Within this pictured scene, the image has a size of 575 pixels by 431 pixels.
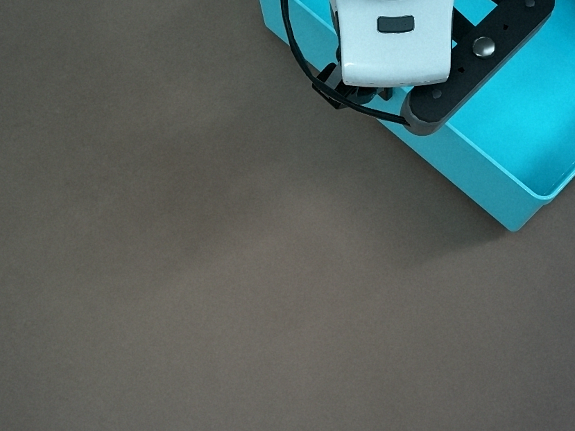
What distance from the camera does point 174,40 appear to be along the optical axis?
87.6 cm

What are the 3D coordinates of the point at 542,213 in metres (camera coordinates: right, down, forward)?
(0.226, -0.002, 0.799)

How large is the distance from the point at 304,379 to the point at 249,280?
100 mm

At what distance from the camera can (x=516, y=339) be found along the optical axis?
768mm

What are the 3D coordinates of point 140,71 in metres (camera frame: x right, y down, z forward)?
(-0.142, -0.140, 0.869)

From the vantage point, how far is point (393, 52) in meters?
0.52

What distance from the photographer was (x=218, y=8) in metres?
0.88

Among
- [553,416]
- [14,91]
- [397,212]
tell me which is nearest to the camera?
[553,416]

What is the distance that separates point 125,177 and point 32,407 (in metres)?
0.22

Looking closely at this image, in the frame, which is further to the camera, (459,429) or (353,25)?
(459,429)

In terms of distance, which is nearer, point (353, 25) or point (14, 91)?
point (353, 25)

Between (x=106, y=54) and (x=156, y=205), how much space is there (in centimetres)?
16.6

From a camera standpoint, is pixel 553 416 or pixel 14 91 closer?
pixel 553 416

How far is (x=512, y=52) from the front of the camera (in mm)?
564

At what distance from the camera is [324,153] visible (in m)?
0.83

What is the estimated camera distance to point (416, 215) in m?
0.81

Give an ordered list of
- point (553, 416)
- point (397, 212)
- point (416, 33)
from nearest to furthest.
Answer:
1. point (416, 33)
2. point (553, 416)
3. point (397, 212)

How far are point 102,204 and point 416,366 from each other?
1.048ft

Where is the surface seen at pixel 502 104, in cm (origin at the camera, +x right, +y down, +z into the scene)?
(19.5, -10.1, 81.7)

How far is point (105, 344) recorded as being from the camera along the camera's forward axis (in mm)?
792

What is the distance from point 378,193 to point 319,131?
8.2 centimetres

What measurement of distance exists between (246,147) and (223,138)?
0.078 ft

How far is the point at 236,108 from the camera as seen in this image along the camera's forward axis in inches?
33.47
